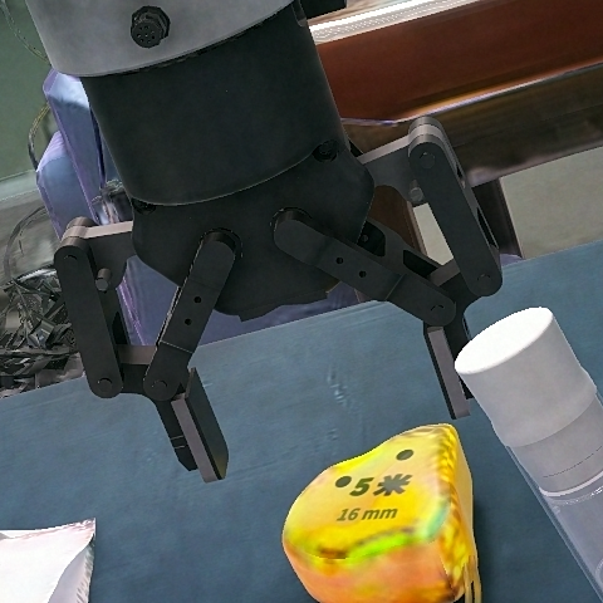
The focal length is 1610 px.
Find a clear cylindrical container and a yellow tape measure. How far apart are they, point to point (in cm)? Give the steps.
Clear cylindrical container: pixel (591, 470), depth ≈ 29.6 cm
Yellow tape measure: pixel (390, 539), depth ≈ 56.9 cm
Difference across the image ≈ 6.0 cm
Depth difference = 56.9 − 29.6 = 27.3 cm
Distance = √(difference across the image² + depth difference²) = √(6.0² + 27.3²) = 28.0 cm
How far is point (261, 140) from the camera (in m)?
0.497
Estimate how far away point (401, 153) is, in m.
0.527
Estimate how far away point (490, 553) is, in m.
0.604
